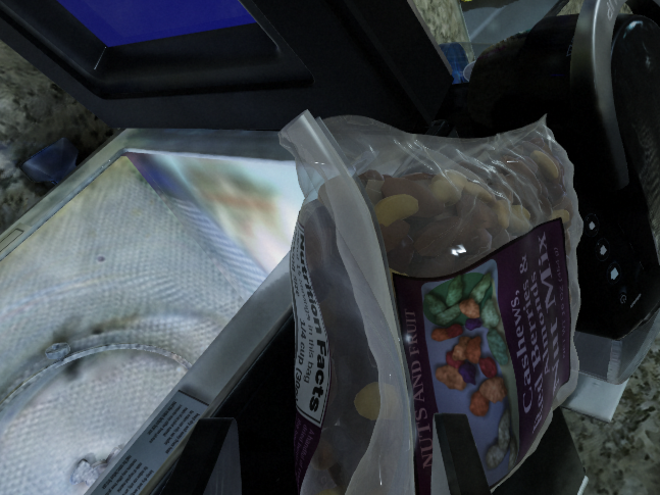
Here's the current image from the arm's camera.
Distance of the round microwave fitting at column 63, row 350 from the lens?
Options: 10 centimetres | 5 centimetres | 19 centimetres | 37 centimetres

37 centimetres

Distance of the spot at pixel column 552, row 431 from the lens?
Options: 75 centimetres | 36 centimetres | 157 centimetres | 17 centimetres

36 centimetres

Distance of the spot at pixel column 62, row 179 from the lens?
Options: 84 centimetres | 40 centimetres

40 centimetres

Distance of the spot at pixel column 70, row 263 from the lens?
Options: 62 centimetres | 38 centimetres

38 centimetres

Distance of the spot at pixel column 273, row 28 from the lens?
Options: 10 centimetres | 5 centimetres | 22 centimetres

22 centimetres

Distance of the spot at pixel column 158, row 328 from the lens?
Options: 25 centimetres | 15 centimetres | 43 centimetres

43 centimetres

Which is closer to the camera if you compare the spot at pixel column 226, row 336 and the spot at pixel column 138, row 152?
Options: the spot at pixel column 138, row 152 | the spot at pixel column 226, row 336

the spot at pixel column 226, row 336

